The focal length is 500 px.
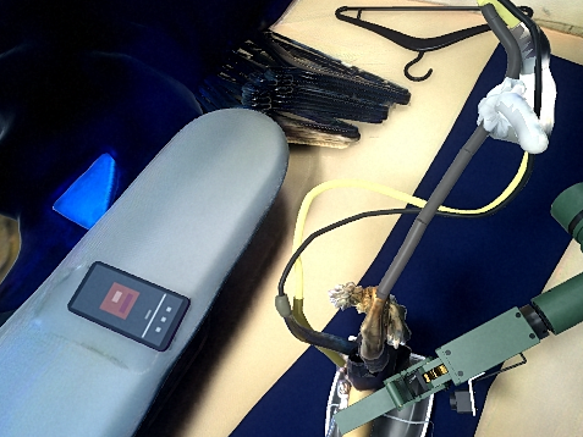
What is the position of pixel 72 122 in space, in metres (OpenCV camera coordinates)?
(-0.399, -0.175, 0.908)

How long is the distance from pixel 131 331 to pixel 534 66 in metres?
0.54

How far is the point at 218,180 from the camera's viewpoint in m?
0.74

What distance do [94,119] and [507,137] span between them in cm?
73.2

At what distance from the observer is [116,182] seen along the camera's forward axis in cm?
88.3

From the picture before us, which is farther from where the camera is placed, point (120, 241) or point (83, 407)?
point (120, 241)

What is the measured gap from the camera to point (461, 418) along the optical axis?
0.65 metres

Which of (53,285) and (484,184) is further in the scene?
(484,184)

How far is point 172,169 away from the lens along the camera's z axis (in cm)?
75.2

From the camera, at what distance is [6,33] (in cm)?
105.6

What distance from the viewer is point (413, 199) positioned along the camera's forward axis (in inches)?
22.03

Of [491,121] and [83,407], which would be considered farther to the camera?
[83,407]

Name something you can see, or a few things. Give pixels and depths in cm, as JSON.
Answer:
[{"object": "phone", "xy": [114, 297], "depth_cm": 65.1}, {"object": "grey sleeve ironing board", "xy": [183, 214], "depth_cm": 71.9}, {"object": "black plastic hanger", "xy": [410, 42], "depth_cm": 93.5}]

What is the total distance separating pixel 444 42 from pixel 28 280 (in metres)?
0.86

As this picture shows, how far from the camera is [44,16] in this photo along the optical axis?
103.1cm

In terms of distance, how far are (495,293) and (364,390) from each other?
0.28m

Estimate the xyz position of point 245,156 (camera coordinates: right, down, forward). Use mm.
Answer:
(-70, -92, 743)

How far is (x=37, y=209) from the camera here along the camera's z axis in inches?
35.54
